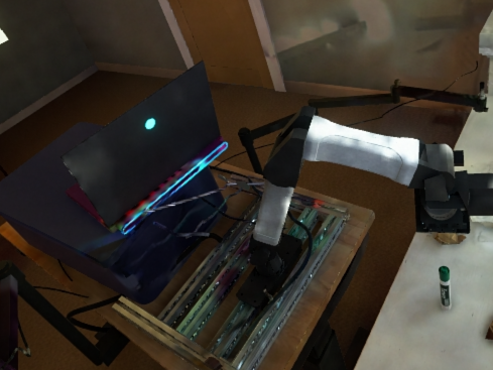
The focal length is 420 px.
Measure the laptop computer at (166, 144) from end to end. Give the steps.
True size ≈ 42.6 cm
Edges: (78, 204), (215, 112)
Size in pixels = √((215 - 78)² + (204 - 112)²) = 165 px
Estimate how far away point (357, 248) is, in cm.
107.6
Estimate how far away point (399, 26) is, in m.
2.471
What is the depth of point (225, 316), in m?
0.991
